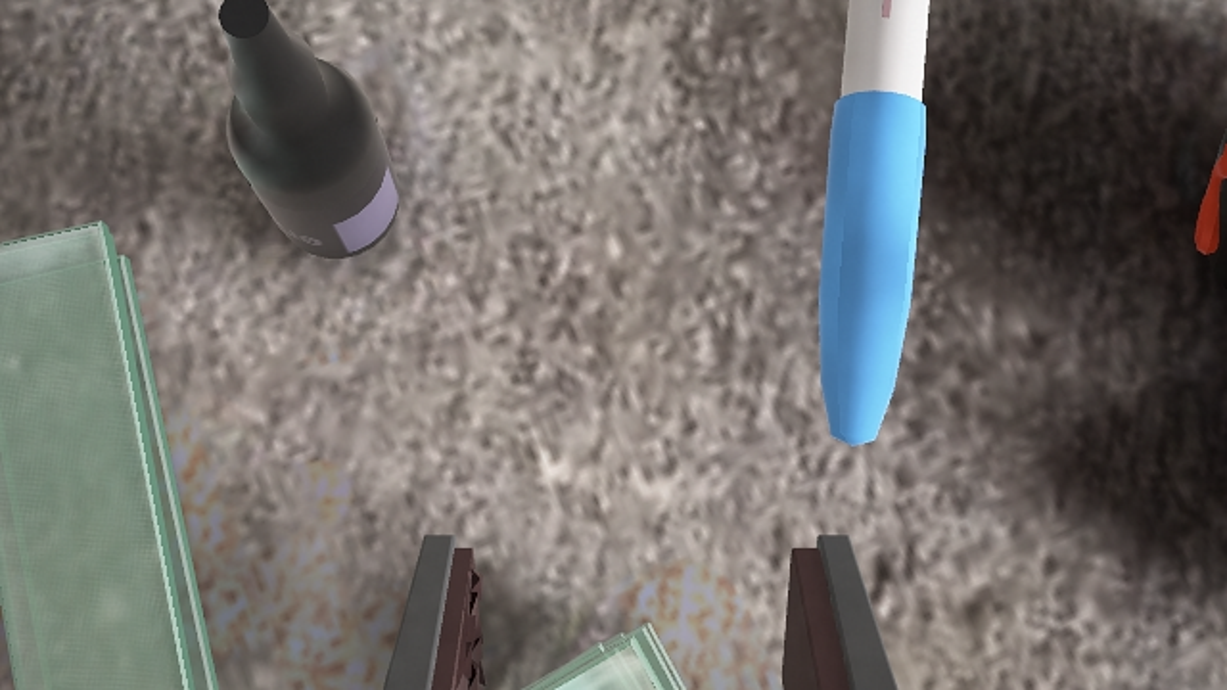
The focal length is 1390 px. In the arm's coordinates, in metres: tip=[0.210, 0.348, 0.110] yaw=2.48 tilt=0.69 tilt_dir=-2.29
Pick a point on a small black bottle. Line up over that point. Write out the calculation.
Small black bottle: pixel (324, 163)
Going straight down, the gripper lands at: (599, 612)
Offset right in the picture ≈ -0.047 m
Offset up in the picture ≈ 0.073 m
Picture right, in the arm's axes = (cos(yaw), sin(yaw)) = (cos(2.48), sin(2.48)) = (-0.789, 0.614)
Picture up, in the arm's axes = (-sin(yaw), cos(yaw)) = (-0.614, -0.789)
Move = offset right × picture right + offset up × picture up = -0.047 × (-0.789, 0.614) + 0.073 × (-0.614, -0.789) = (-0.008, -0.086) m
New position = tip + move = (0.210, 0.348) + (-0.008, -0.086) = (0.202, 0.262) m
Distance to move = √((-0.008)² + (-0.086)²) = 0.086 m
Already lined up (within 0.02 m)? 0.086 ≥ 0.02, so no
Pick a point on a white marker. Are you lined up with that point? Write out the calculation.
White marker: pixel (880, 35)
Going straight down, the gripper lands at: (599, 612)
Offset right in the picture ≈ 0.036 m
Offset up in the picture ≈ 0.079 m
Picture right, in the arm's axes = (cos(yaw), sin(yaw)) = (cos(2.48), sin(2.48)) = (-0.789, 0.614)
Picture up, in the arm's axes = (-sin(yaw), cos(yaw)) = (-0.614, -0.789)
Move = offset right × picture right + offset up × picture up = 0.036 × (-0.789, 0.614) + 0.079 × (-0.614, -0.789) = (-0.077, -0.040) m
New position = tip + move = (0.210, 0.348) + (-0.077, -0.040) = (0.133, 0.308) m
Distance to move = √((-0.077)² + (-0.040)²) = 0.087 m
Lined up (within 0.02 m)? 0.087 ≥ 0.02, so no
